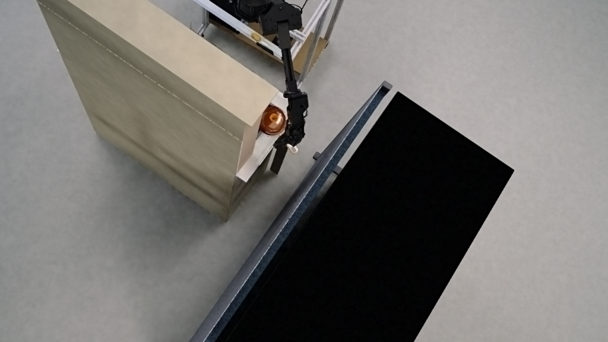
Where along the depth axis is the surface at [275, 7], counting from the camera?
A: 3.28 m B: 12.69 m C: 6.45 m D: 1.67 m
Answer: D
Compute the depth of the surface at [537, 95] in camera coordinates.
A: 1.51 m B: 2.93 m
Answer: B
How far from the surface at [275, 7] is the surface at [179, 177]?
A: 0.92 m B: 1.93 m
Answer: A
